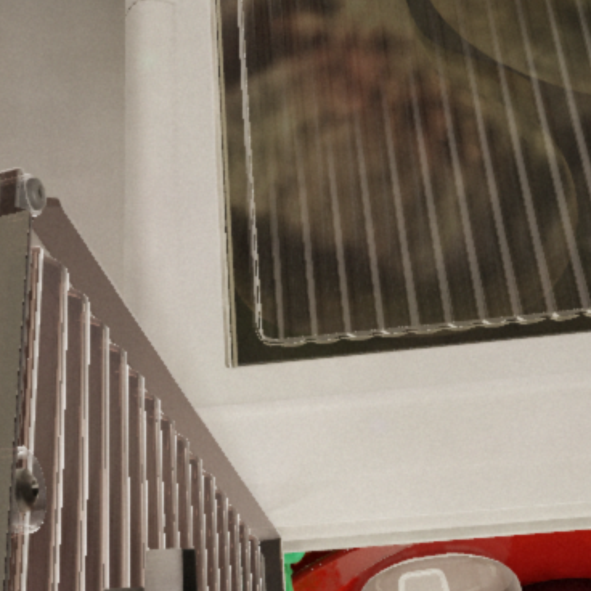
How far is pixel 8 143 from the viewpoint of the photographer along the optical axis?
3.132 ft

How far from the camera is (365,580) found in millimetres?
507

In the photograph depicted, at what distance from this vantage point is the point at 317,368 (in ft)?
1.348

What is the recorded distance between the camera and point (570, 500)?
37.7 centimetres

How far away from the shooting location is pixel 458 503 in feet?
1.245

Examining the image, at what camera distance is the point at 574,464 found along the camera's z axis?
38.4 cm

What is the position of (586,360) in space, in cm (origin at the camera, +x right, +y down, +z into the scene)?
(9.5, 2.2, 40.4)

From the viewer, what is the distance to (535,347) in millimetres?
409

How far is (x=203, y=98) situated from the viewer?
1.588ft

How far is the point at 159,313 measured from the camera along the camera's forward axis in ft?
1.407
